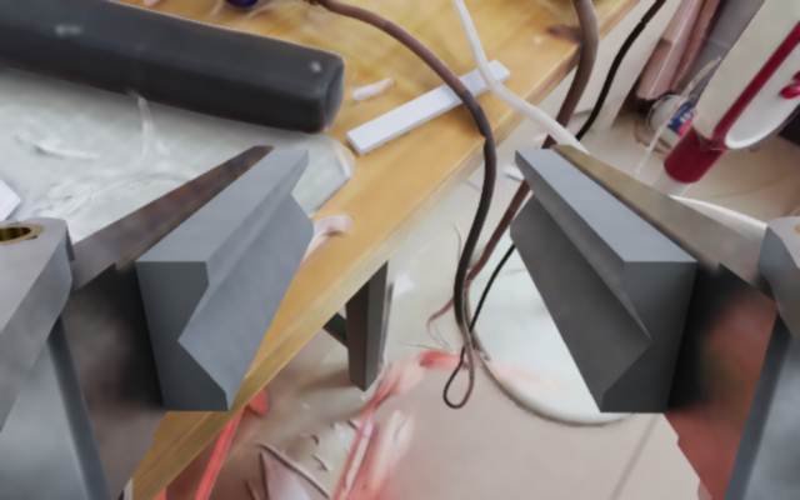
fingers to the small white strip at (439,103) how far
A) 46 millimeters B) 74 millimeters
B

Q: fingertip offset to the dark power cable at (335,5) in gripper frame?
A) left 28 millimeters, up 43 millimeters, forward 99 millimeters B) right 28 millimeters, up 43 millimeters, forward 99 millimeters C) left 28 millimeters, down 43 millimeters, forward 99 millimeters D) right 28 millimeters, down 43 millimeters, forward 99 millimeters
A

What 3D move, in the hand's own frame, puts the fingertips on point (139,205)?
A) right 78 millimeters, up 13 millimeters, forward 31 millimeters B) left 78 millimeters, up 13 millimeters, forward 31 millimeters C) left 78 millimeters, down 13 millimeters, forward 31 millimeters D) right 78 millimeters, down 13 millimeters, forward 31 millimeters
C

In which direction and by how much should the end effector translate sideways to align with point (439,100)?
right 10 millimeters

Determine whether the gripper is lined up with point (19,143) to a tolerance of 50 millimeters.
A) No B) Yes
A

